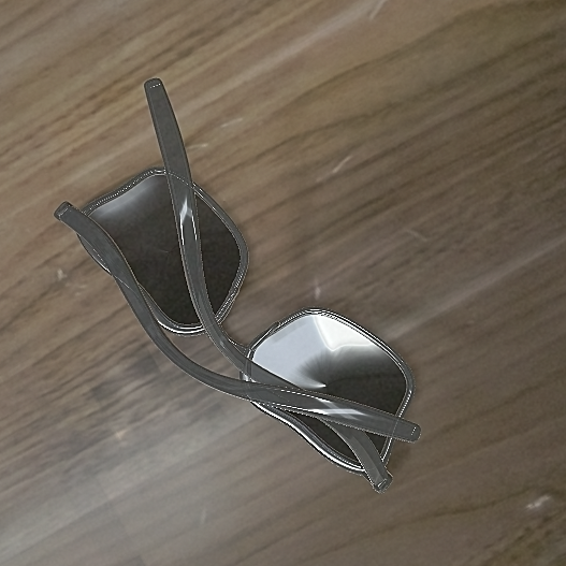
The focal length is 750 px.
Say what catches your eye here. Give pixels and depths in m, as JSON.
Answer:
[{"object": "glasses", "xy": [158, 213], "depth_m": 0.267}]

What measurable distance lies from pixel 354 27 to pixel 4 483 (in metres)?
0.207

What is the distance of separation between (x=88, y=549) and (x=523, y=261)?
185 mm

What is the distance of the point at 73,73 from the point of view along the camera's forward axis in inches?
10.87

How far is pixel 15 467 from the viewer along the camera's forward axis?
10.73 inches

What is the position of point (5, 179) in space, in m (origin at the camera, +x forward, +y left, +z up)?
(0.276, 0.101, 0.038)

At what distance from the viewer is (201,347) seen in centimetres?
26.9

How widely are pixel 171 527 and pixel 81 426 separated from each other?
1.90 inches

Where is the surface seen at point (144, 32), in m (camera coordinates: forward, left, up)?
(0.275, 0.051, 0.092)

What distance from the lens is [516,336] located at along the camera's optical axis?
0.262m

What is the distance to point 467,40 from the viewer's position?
267 millimetres

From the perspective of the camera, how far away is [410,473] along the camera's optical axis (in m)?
0.263

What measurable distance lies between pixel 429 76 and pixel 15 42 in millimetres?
152

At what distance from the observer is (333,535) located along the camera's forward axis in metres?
0.264

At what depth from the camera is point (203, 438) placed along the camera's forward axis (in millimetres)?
268
